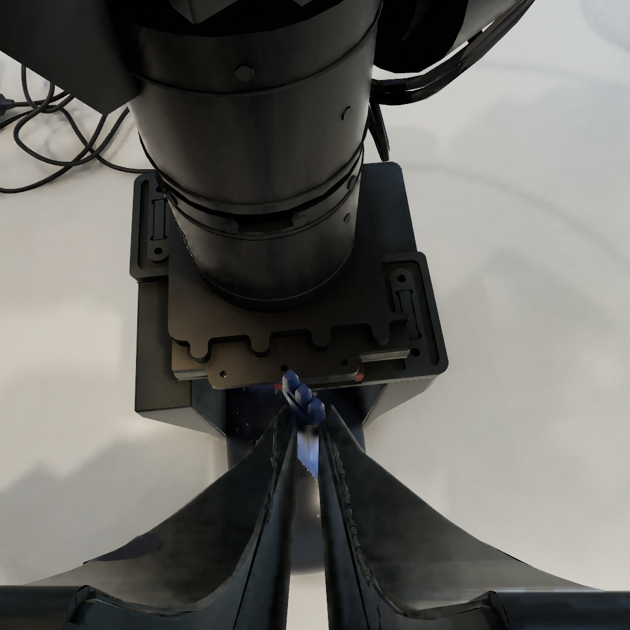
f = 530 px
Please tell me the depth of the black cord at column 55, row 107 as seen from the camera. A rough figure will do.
33 centimetres
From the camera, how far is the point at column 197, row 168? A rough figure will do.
11 centimetres
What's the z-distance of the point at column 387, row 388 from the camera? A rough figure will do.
20 centimetres
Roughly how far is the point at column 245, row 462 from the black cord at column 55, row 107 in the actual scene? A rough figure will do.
33 centimetres
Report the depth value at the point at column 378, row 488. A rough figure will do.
8 centimetres
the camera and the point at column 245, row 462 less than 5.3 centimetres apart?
no
